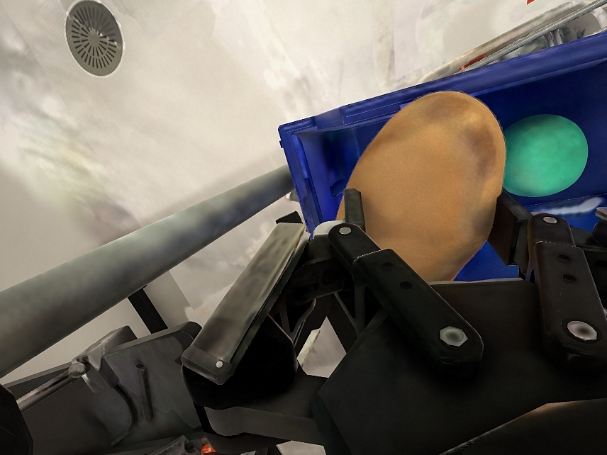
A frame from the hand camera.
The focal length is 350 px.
point [279, 251]/point [536, 132] farther from lens: point [536, 132]
deeper object, point [331, 96] vs point [401, 363]: point [331, 96]
point [377, 427] camera range: 6.2 centimeters
camera range to point [296, 113]: 108.8 centimeters
